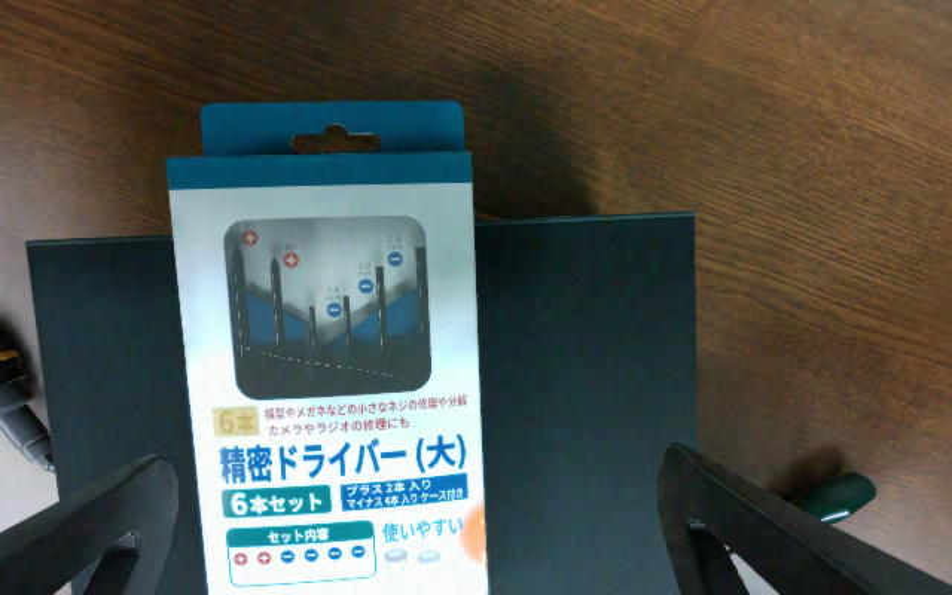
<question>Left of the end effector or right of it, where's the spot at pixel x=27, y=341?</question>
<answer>From what I can see, left.</answer>
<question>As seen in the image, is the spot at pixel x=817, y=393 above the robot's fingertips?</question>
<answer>Yes.</answer>
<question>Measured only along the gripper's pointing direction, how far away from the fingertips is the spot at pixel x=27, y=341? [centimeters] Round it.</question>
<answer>12 cm or so.</answer>
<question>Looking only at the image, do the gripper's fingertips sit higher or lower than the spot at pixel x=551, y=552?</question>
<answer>In the image, the gripper's fingertips appear higher than the spot at pixel x=551, y=552.</answer>
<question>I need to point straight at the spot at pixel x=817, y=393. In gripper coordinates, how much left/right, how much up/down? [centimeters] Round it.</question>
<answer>You'd move 20 cm right and 7 cm down.</answer>
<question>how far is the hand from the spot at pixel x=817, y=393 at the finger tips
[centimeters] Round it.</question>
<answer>It's 25 cm.</answer>
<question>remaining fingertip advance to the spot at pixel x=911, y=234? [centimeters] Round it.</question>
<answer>The spot at pixel x=911, y=234 is 14 cm ahead.</answer>
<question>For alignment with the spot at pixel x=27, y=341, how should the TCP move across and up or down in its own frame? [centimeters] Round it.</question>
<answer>Move the gripper 19 cm left and 3 cm down.</answer>
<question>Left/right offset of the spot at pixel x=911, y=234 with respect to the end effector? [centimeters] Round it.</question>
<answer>It comes to 25 cm right.</answer>
